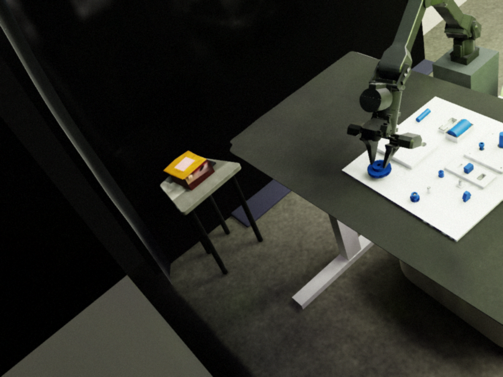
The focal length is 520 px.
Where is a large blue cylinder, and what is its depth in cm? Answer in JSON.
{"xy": [465, 123], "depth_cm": 138.5}
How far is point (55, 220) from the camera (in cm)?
226.4
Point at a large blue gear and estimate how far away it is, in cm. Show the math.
Pixel: (377, 165)
Edges: (367, 169), (391, 169)
Apparent size = 391 - 367 = 24 px
Actual size ≈ 6.3 cm
Distance from the camera = focal length * actual size / apparent size = 520 * 6.3 / 24 = 136.5 cm
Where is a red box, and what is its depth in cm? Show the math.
Pixel: (199, 177)
Edges: (177, 183), (213, 169)
Apparent size = sqrt((213 - 177)^2 + (183 - 169)^2) = 39 px
Actual size ≈ 16.8 cm
Distance from the camera = focal length * actual size / apparent size = 520 * 16.8 / 39 = 224.0 cm
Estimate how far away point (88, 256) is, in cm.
244.8
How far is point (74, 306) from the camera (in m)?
2.518
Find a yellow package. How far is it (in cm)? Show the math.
Pixel: (185, 161)
Edges: (171, 175), (196, 154)
Apparent size = sqrt((196 - 171)^2 + (175 - 154)^2) = 33 px
Actual size ≈ 13.9 cm
Distance from the camera = focal length * actual size / apparent size = 520 * 13.9 / 33 = 219.0 cm
